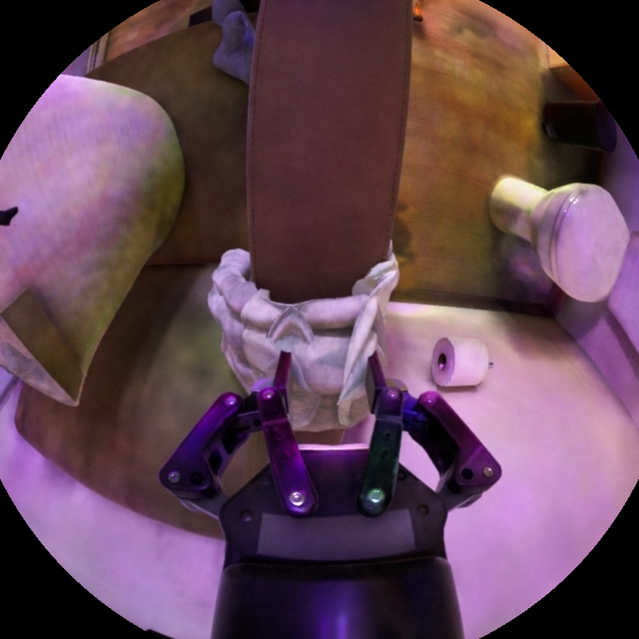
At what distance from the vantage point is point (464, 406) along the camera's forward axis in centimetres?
50.0

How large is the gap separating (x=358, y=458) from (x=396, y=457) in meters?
0.016

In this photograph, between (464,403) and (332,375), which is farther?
(464,403)

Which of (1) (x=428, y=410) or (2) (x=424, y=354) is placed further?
(2) (x=424, y=354)

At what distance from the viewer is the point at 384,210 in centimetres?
14.5

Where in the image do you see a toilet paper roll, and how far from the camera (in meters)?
(468, 361), 0.477 meters

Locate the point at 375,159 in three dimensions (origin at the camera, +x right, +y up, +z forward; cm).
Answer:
(3.4, 9.7, 12.4)

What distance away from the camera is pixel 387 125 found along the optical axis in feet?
0.364

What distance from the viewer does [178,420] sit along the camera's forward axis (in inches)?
9.54

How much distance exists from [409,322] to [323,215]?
703 mm

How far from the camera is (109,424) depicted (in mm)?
220

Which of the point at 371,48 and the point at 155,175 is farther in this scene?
the point at 155,175

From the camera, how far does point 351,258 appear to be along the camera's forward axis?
0.533 feet

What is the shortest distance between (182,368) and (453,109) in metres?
1.051

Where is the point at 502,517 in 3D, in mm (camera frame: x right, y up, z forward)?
(348, -377, 266)

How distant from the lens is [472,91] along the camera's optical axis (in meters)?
0.478

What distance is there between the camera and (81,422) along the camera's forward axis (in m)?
0.211

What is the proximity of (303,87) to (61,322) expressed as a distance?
25.3 cm
